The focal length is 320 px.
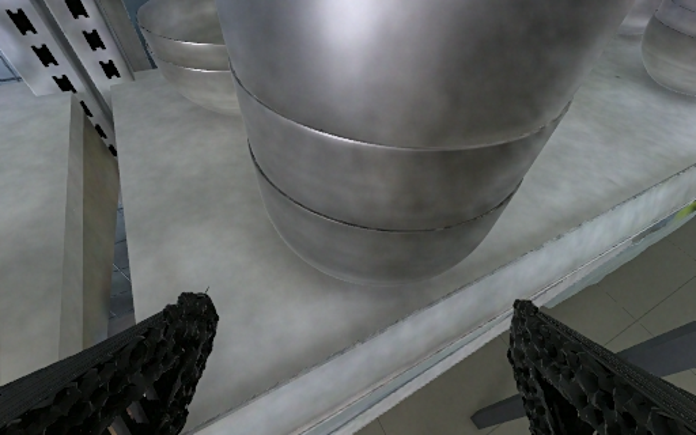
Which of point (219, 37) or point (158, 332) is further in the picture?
point (219, 37)

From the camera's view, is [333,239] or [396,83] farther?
[333,239]

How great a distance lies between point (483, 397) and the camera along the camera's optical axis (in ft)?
3.807

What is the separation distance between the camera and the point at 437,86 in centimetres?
7.3

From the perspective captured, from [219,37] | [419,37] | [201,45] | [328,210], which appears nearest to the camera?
[419,37]

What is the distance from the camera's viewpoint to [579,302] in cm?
142.7

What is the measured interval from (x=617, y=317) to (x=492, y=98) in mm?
1807

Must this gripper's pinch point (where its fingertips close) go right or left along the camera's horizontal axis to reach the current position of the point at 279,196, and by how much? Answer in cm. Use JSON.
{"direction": "left", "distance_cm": 3.0}

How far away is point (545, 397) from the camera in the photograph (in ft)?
0.255

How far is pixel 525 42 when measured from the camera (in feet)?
0.220

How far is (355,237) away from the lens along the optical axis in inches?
4.68

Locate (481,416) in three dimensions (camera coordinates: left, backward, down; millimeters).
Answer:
(-438, -1040, 652)

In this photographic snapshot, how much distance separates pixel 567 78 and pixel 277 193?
9.8cm

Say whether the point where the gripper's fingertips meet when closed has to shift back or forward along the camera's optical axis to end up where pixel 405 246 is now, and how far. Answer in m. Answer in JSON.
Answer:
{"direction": "forward", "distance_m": 0.021}

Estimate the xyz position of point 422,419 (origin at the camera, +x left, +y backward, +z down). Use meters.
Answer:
(-0.258, -1.106, 0.703)

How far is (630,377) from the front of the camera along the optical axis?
58mm

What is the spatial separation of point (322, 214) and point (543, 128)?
2.98 inches

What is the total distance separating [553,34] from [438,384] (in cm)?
132.5

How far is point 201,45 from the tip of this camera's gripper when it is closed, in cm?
18.4

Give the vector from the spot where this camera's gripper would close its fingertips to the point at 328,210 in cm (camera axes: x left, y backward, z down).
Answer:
(1.0, -1.4, -3.2)

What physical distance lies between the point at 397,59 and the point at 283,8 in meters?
0.028

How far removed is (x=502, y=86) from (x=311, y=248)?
0.303 ft

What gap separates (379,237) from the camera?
11.6 cm

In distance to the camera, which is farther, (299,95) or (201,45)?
(201,45)

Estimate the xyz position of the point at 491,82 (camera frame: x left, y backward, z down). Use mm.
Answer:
(-33, -73, -31)

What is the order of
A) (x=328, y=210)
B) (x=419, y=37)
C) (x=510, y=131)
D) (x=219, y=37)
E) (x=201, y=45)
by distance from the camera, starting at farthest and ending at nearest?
(x=219, y=37) → (x=201, y=45) → (x=328, y=210) → (x=510, y=131) → (x=419, y=37)

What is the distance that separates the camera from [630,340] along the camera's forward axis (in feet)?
4.361
